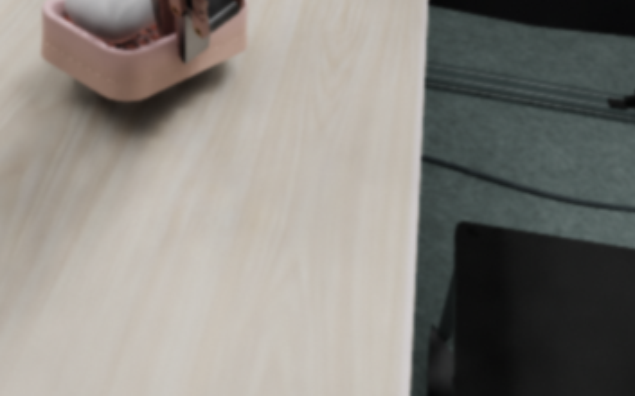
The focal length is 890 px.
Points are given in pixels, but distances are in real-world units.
How far is it from the spot at (216, 15) over to the spot at (601, 251)? The distance is about 65.3cm.
Okay, the spot at (153, 162) versus the spot at (628, 98): which one's closer to the camera? Closer: the spot at (153, 162)
How far is the spot at (486, 62) from me, looking through this camera? It's roughly 197.1cm from the lens.
Check which of the spot at (317, 215) and the spot at (353, 371) is farther from the camera. The farther one is the spot at (317, 215).
